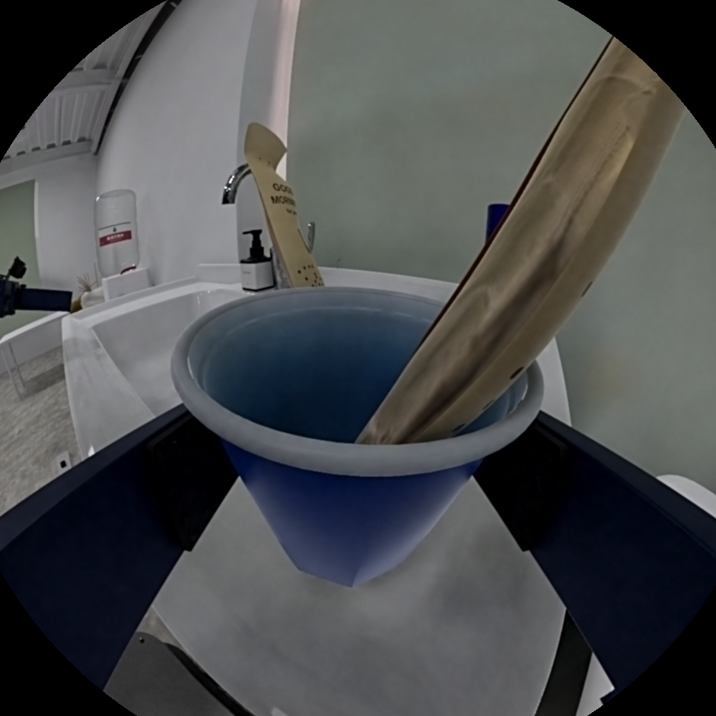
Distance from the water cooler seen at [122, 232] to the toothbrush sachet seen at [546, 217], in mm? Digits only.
1817
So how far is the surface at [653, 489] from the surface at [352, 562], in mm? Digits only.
60
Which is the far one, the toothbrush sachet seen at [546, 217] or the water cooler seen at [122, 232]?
water cooler
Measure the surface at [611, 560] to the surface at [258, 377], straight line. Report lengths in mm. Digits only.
90
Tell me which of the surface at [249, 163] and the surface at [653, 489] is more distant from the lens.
surface at [249, 163]
